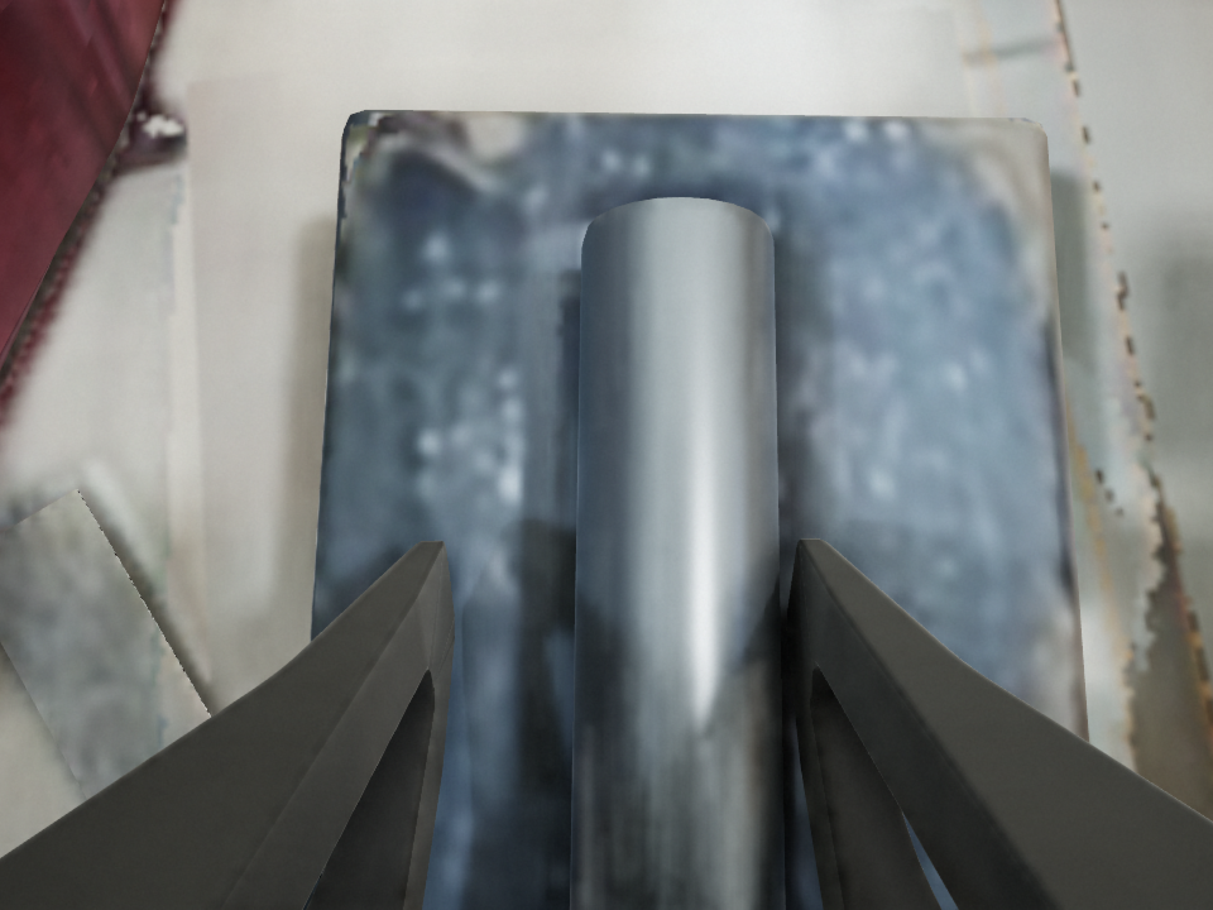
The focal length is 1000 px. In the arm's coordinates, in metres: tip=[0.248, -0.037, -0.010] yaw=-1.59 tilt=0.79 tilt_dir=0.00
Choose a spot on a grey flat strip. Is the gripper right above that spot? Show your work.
Grey flat strip: pixel (125, 674)
Going straight down, the gripper lands at: (622, 582)
Offset right in the picture: about -0.081 m
Offset up in the picture: about -0.013 m
Picture right, in the arm's axes = (cos(yaw), sin(yaw)) = (cos(-1.59), sin(-1.59)) = (-0.019, -1.000)
Picture up, in the arm's axes = (-sin(yaw), cos(yaw)) = (1.000, -0.019)
Move = offset right * picture right + offset up * picture up = -0.081 * (-0.019, -1.000) + (-0.013) * (1.000, -0.019) = (-0.011, 0.081) m
Goal = tip + move = (0.248, -0.037) + (-0.011, 0.081) = (0.237, 0.044) m
Distance to move = sqrt((-0.011)^2 + 0.081^2) = 0.082 m
Lined up (within 0.02 m)? 0.082 >= 0.02, so no
